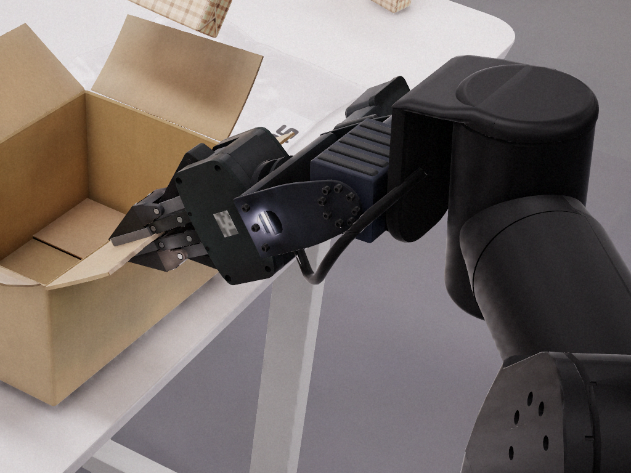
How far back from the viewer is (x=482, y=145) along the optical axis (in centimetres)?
82.5

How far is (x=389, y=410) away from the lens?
234.9 cm

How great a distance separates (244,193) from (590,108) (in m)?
0.214

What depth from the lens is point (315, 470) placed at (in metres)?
2.230

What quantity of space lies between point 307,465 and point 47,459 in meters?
1.190

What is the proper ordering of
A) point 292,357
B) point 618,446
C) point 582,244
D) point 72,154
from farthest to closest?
point 292,357 → point 72,154 → point 582,244 → point 618,446

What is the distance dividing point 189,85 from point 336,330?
1.291 m

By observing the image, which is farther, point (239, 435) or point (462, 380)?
point (462, 380)

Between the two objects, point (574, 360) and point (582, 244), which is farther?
point (582, 244)

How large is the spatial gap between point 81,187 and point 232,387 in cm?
109.0

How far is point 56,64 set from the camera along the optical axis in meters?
1.248

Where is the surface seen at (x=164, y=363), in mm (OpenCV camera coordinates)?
(-108, 91, 1161)

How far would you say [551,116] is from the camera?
0.818 m

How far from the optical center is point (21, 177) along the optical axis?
1.216m

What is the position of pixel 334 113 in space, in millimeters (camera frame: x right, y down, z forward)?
(17, -111, 1465)

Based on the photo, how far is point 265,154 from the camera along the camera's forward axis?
983mm

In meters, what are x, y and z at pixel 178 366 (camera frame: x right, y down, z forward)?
(-0.099, 0.094, 1.168)

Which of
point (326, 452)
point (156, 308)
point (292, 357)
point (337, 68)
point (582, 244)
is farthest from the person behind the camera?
point (326, 452)

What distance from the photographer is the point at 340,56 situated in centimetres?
155.1

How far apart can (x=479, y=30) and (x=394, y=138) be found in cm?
79.5

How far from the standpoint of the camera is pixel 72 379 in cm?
110.7

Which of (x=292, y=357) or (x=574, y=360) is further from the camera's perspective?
(x=292, y=357)

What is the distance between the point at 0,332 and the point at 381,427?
4.208ft
